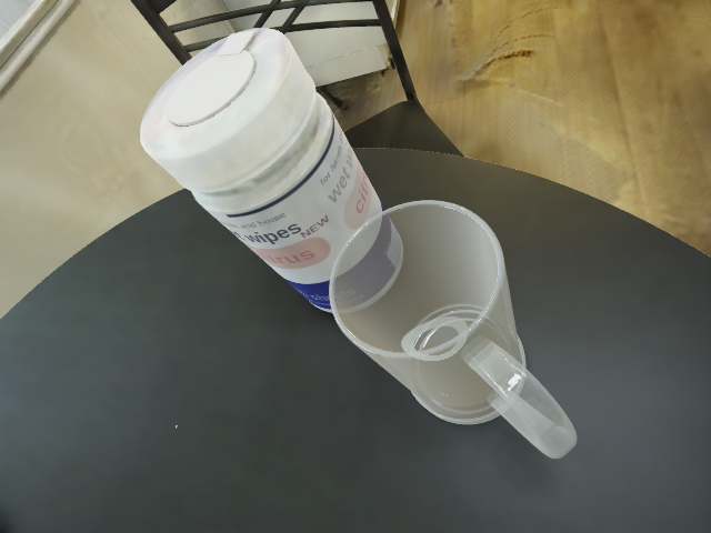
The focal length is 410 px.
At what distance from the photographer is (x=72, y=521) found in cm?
38.2

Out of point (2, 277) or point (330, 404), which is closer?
point (330, 404)

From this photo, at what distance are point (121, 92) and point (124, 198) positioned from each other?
319mm

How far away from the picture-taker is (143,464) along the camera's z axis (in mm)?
382

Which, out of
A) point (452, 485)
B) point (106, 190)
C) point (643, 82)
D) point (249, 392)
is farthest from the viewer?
point (643, 82)

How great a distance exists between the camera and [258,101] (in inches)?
8.24

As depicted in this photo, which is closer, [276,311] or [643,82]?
[276,311]

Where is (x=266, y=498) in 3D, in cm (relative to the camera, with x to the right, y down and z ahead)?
(-7.0, 18.2, 32.2)

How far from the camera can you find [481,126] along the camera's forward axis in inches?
56.98

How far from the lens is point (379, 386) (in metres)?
0.331

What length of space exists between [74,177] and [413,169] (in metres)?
1.050

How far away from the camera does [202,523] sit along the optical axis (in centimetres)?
33.2

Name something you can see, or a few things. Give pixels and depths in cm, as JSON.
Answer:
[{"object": "clear mug", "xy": [458, 359], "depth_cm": 18.2}, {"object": "white wipes canister", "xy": [271, 110], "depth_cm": 21.3}]

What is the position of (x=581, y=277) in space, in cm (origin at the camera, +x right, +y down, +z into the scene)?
(17.2, 0.8, 31.1)

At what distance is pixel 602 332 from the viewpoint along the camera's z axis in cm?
28.7

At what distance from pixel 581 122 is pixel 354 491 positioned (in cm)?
136.9

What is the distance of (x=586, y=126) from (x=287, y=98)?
134.8cm

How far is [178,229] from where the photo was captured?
1.786 feet
